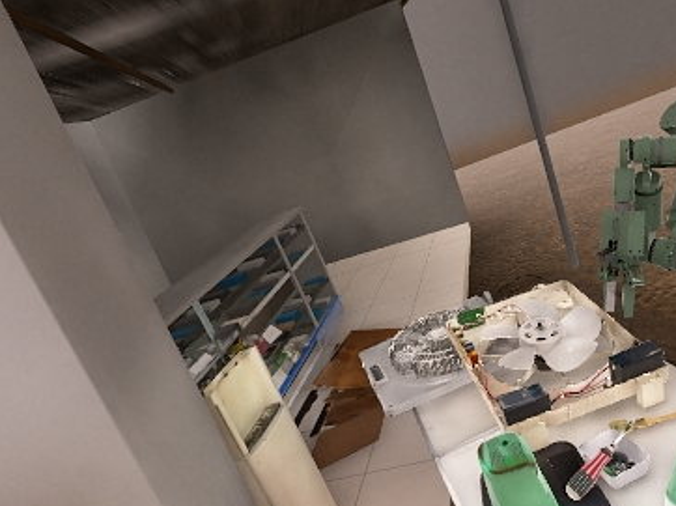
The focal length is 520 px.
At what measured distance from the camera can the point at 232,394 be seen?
72.14 inches

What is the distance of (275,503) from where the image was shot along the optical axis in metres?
1.77

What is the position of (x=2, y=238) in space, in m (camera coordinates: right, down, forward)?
(-0.520, -0.024, 0.941)

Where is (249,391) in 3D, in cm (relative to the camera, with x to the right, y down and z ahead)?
(-27.7, 48.9, 191.3)

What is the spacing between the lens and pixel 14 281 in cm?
95.4

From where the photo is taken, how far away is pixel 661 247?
112.0 centimetres

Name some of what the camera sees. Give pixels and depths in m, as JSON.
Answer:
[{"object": "black rectangular box", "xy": [635, 359], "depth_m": 1.005}, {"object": "white fan blade", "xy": [579, 338], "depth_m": 1.112}]

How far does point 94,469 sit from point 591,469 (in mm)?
891

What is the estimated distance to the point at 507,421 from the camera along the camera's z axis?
1019 millimetres

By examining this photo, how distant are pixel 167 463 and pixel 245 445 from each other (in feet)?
2.13

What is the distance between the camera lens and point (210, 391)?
1.70 metres

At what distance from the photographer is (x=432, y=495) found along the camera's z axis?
6.388ft

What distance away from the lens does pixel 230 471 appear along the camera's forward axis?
1.48m
